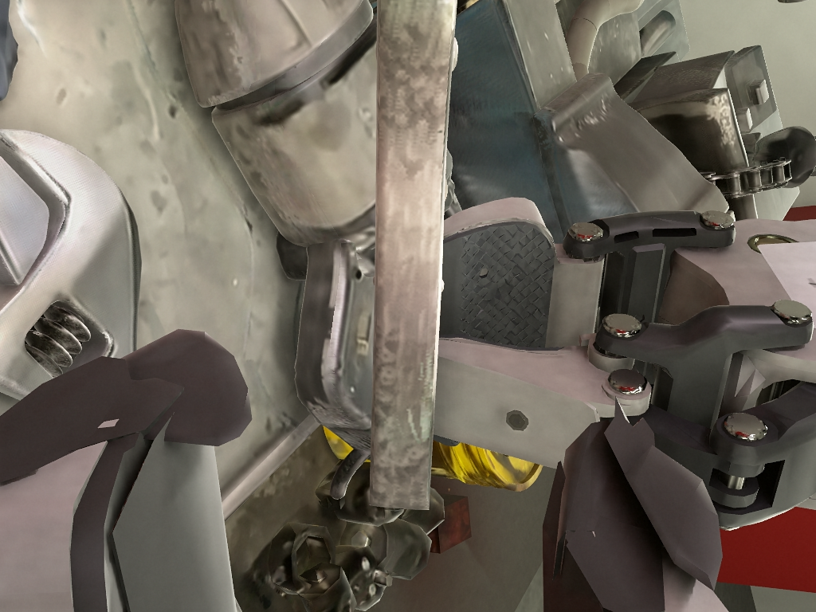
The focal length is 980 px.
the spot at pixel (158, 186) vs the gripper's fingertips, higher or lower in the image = higher
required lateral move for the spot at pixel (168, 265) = left
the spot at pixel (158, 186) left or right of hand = left
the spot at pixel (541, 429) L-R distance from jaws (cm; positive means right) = 2.9
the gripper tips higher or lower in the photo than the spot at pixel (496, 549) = higher
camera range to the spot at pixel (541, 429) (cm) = 20.3
